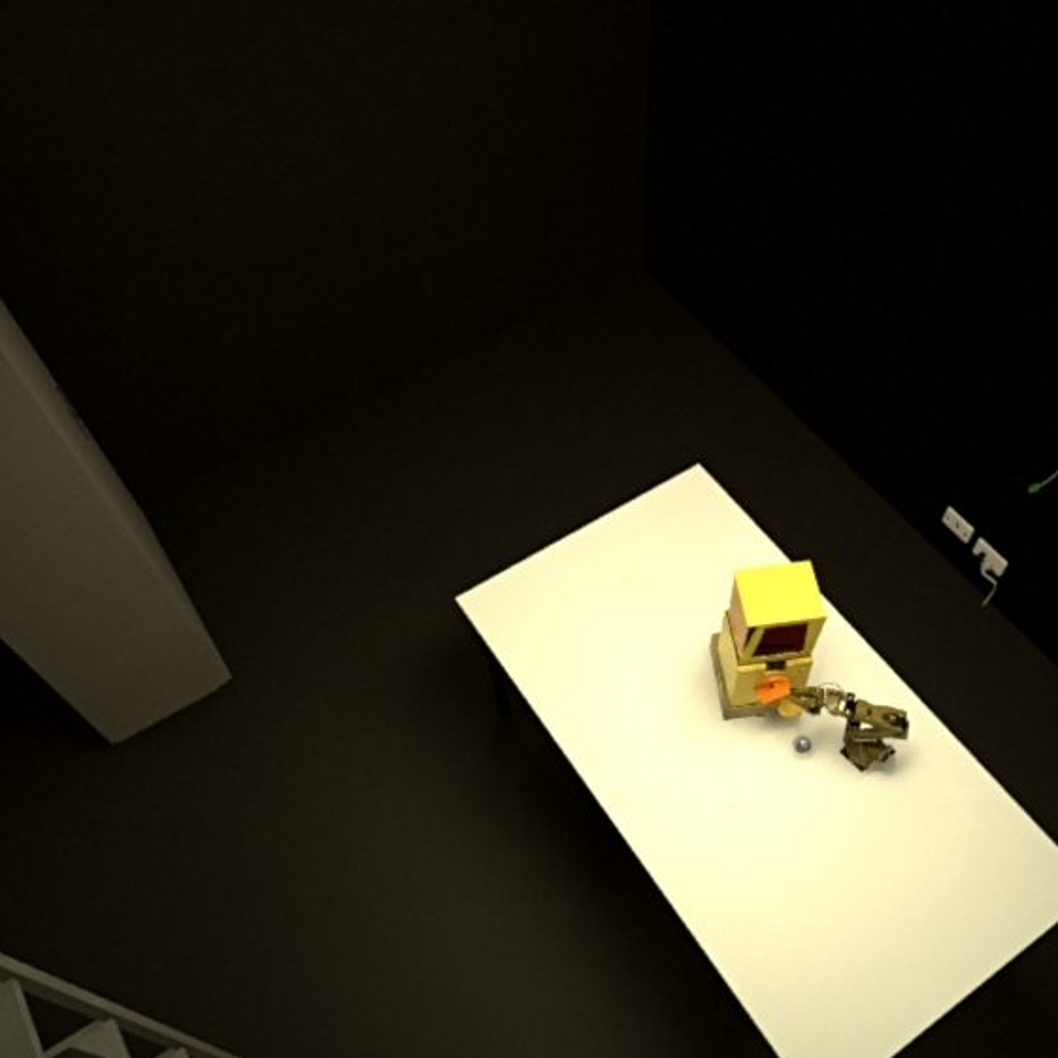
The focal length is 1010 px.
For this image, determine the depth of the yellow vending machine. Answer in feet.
About 8.3 ft.

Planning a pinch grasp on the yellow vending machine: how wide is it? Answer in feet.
About 0.8 ft.

